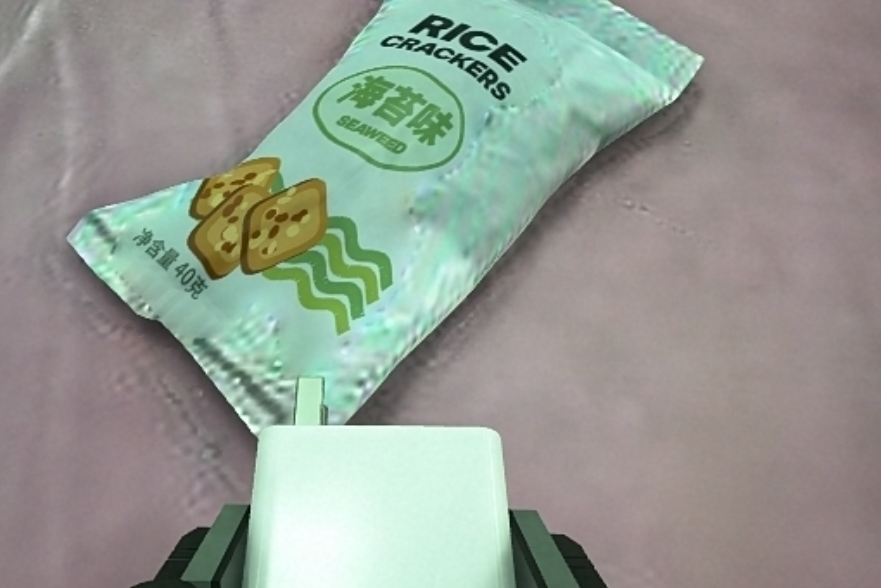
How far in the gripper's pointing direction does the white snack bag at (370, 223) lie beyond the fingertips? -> 0.089 metres
